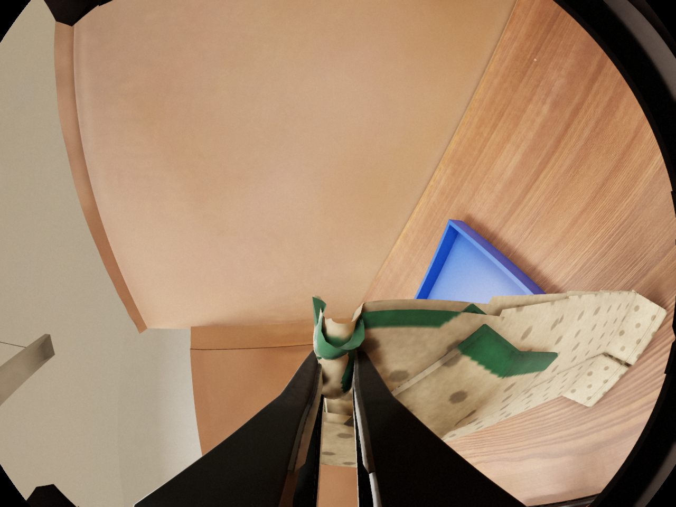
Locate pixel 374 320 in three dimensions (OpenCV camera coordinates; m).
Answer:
(0.012, 0.022, 0.088)

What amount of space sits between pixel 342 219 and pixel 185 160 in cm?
37.2

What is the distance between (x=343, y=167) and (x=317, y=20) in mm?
291

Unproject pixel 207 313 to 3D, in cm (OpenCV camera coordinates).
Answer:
(-41.1, 18.9, 78.7)

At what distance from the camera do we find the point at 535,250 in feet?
1.20

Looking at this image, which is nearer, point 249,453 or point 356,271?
point 249,453

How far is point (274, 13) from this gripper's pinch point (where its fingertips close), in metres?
0.44

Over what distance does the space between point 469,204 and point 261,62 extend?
461 mm

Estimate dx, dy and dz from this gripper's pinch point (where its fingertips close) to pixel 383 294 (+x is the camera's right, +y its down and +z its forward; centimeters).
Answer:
(13.9, 8.4, 72.7)

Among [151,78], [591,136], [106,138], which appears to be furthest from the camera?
[106,138]

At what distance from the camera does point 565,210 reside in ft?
1.02

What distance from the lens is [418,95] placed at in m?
0.44

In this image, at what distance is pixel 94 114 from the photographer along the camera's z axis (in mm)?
293

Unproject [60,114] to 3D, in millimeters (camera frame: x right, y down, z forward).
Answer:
(-464, -233, 245)

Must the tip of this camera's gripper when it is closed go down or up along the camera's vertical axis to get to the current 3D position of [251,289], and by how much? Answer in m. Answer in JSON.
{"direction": "down", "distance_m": 0.063}

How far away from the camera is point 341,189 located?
57.8 centimetres

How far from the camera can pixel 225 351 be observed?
0.80 m

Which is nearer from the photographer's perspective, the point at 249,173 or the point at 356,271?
the point at 249,173

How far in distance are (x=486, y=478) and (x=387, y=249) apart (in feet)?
2.49

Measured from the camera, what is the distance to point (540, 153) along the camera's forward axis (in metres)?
0.34

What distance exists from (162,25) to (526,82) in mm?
598

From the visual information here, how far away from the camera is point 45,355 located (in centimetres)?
85.7

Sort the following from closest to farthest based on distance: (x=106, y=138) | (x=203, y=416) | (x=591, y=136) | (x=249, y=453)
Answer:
(x=249, y=453), (x=591, y=136), (x=106, y=138), (x=203, y=416)

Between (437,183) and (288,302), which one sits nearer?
(437,183)

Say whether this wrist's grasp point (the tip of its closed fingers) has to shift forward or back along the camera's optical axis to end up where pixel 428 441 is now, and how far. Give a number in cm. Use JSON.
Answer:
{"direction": "back", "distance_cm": 5.5}

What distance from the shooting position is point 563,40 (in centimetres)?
24.0

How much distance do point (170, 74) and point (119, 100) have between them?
10.4 cm
